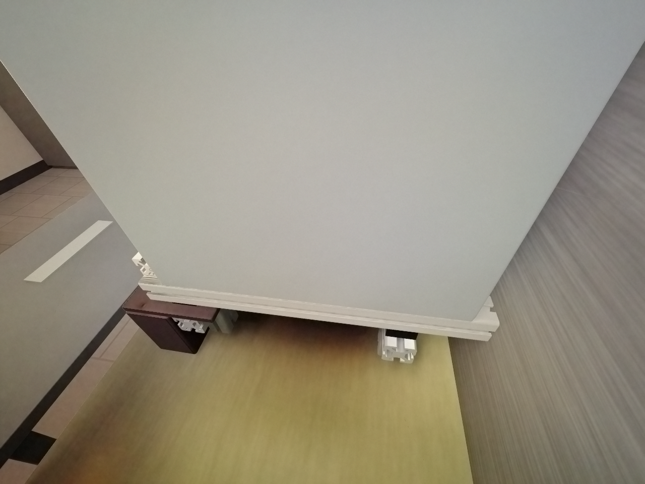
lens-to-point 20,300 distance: 0.56 m
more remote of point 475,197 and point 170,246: Point 170,246
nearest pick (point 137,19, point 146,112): Point 137,19
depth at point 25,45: 0.17 m
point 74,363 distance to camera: 0.46 m
